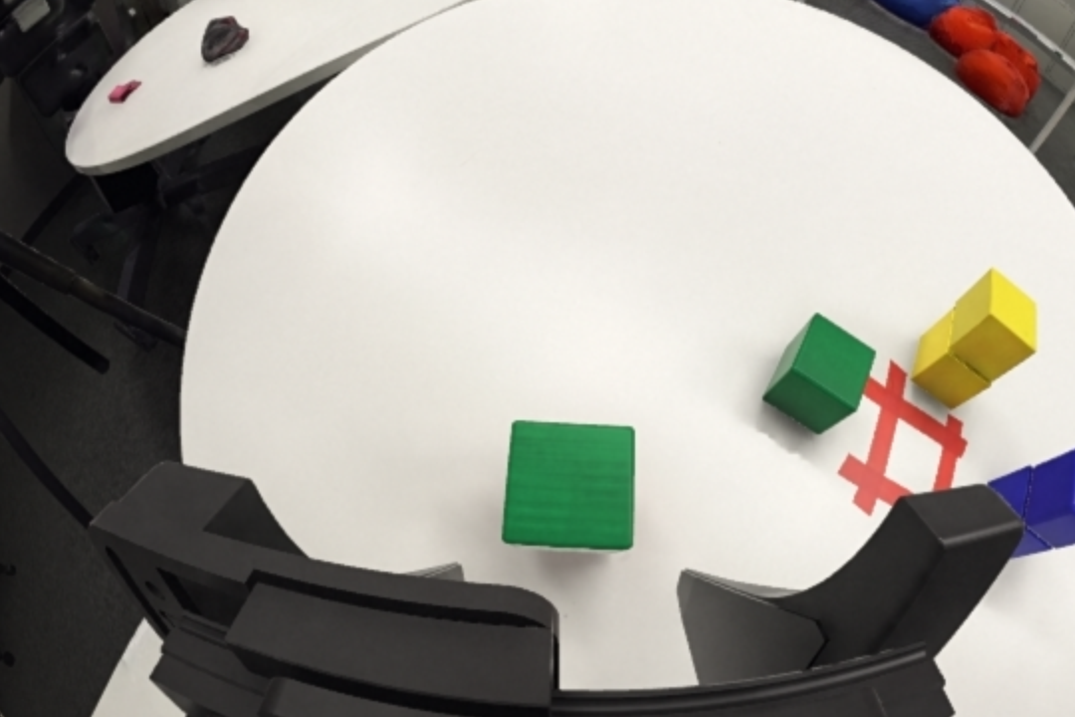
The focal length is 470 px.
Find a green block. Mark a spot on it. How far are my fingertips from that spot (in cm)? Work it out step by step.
Where the fingertips would meet: at (571, 579), depth ≈ 14.8 cm
Green block: at (544, 510), depth ≈ 17.1 cm
Ahead = object depth - fingertip depth = 17.1 - 14.8 = 2.3 cm
Right of the fingertips ≈ -1.1 cm
Down from the fingertips ≈ -1.7 cm
Total distance = √(ahead² + right² + down²) = √(2.3² + (-1.1)² + (-1.7)²) = 3.1 cm
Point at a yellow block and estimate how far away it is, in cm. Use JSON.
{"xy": [988, 315], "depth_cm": 22.6}
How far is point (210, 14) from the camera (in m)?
0.689
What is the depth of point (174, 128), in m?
0.447
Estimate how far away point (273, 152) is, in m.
0.411
